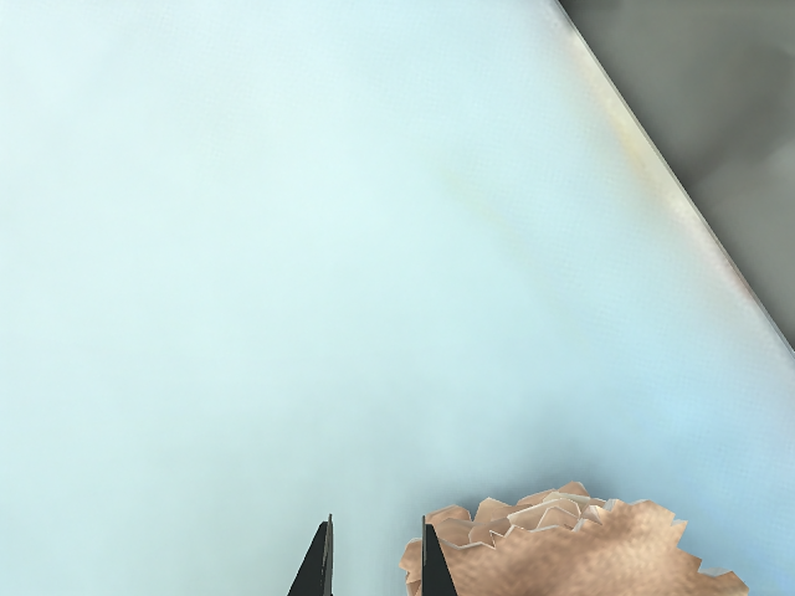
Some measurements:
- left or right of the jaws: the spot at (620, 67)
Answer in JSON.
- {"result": "right"}
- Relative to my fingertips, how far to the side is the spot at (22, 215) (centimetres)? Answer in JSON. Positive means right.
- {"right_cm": -8.5}
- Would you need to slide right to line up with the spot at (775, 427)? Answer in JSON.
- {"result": true}
